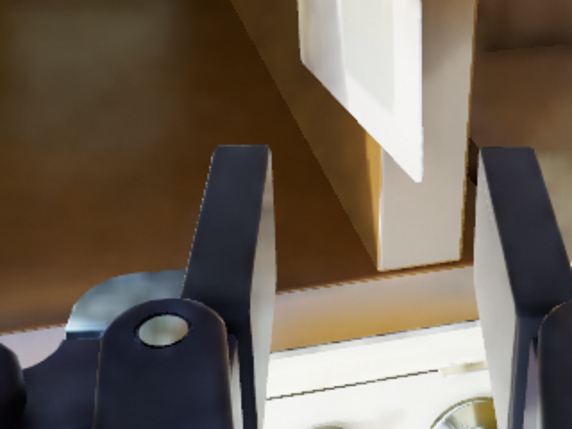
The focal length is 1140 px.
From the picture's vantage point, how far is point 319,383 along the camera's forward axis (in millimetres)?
771

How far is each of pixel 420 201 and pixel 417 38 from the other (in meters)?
0.06

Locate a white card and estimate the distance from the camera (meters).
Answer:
(353, 59), 0.225 meters

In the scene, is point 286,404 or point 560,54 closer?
point 560,54

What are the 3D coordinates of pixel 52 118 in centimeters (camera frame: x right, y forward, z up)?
(-6.2, 30.8, 2.6)

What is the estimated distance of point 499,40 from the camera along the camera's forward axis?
30.6cm

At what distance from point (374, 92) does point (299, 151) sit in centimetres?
7.8

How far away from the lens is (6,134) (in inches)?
11.82

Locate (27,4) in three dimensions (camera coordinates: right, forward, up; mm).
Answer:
(-87, 386, 71)

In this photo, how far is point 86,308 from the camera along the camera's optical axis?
0.396ft

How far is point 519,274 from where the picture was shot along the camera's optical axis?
0.388 ft

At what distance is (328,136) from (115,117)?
0.07 metres

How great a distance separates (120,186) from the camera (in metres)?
0.28

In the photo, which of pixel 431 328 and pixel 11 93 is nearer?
pixel 11 93

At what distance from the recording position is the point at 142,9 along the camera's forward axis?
38.0cm

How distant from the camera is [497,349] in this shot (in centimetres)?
12.8

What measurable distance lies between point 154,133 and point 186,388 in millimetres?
204

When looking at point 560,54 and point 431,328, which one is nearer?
point 560,54
